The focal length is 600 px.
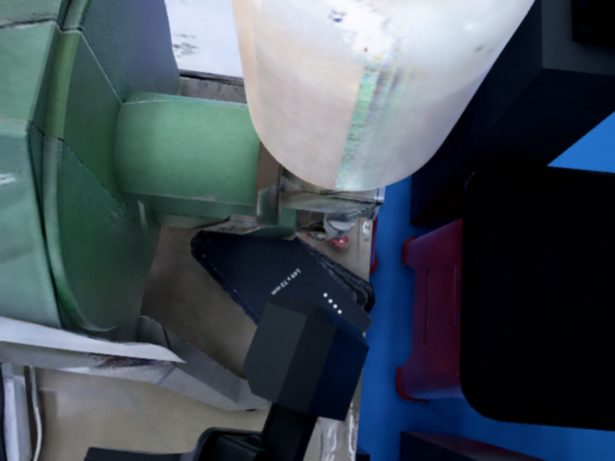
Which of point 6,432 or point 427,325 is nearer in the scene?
point 6,432

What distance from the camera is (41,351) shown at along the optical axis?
1.674 feet

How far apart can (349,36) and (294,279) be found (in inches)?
14.24

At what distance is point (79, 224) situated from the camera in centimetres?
31.4

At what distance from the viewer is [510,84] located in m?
0.838

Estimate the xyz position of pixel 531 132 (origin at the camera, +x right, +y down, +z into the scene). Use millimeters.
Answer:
(340, -149, 905)

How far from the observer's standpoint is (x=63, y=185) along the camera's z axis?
288 mm

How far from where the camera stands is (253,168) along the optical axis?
360mm

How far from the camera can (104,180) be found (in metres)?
0.346

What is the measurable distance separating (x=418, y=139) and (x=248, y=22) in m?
0.080

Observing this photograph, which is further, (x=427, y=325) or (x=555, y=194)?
(x=427, y=325)

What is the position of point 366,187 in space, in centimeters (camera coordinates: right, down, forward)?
(2.7, -2.0, 27.5)

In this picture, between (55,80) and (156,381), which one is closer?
(55,80)

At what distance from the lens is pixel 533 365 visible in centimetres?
89.2

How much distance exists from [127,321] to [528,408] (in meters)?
0.652

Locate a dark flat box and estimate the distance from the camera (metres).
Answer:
(247, 311), 0.506 metres

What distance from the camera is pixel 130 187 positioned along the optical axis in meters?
0.377

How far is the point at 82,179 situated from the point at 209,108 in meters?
0.094
